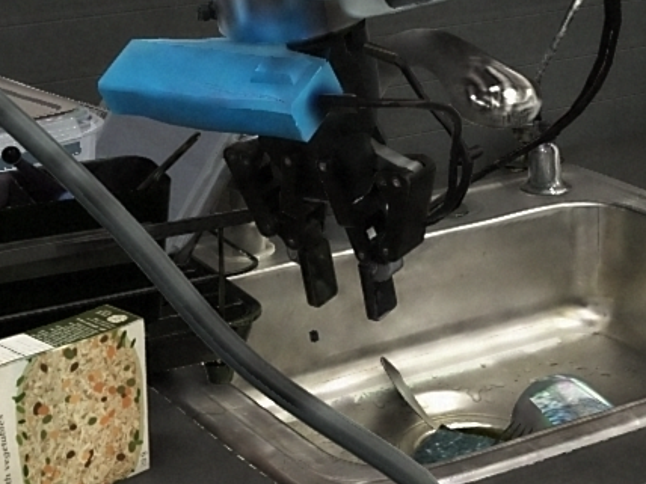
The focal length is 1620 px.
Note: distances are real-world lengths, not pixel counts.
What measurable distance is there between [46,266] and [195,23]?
18.40 inches

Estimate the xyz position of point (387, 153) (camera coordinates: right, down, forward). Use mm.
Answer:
(35, -49, 888)

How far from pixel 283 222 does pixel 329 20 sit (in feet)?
0.509

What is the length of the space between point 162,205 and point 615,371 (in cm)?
53.2

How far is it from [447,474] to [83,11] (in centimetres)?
58.0

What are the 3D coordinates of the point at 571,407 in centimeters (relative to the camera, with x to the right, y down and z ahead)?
(17.5, 11.7, 112.6)

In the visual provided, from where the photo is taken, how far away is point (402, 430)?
51.42 inches

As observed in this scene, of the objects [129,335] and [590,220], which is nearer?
[129,335]

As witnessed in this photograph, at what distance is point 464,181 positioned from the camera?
33.18 inches

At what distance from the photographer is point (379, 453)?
0.314 meters

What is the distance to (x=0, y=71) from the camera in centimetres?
130.7

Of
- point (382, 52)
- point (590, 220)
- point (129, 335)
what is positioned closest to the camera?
point (382, 52)

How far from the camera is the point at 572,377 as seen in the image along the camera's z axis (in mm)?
1178

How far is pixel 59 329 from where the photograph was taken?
91.2cm

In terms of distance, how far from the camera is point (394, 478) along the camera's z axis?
31.4cm

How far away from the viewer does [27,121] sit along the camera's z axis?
1.099 ft

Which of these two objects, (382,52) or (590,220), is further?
(590,220)

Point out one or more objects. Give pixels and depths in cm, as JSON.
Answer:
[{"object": "tap spout", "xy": [477, 97], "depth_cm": 107.9}]
